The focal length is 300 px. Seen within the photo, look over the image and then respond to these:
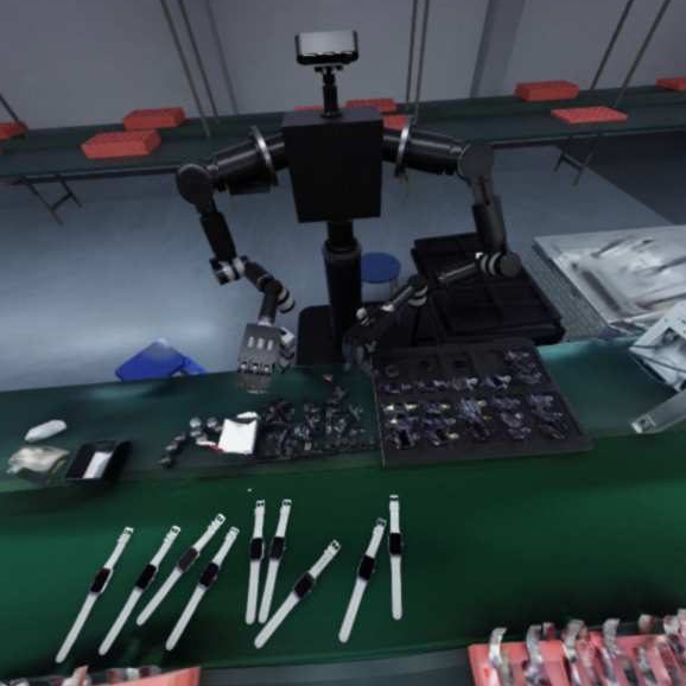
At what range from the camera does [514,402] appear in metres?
0.908

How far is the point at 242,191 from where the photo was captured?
970mm

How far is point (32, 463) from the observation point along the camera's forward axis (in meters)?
0.877

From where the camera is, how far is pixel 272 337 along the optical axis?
897mm

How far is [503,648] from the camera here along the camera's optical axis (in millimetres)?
566

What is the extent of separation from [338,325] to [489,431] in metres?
0.829

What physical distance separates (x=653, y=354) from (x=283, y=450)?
1.254 meters

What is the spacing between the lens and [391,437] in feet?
2.782

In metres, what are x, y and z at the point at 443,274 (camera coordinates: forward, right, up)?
(1.007, 0.346, 0.230)

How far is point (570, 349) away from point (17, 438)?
1.903 metres

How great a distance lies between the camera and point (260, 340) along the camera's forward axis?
2.921 feet

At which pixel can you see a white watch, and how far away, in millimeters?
(150, 570), 729 millimeters

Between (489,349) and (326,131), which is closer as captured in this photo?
(326,131)

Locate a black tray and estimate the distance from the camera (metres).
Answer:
(484, 355), 1.059 metres

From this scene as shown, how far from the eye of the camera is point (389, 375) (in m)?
1.020

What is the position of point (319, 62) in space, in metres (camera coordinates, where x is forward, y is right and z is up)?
(0.766, -0.055, 0.710)

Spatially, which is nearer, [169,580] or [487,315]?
[169,580]

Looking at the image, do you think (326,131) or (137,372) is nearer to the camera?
(326,131)

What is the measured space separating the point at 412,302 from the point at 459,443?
0.480 m
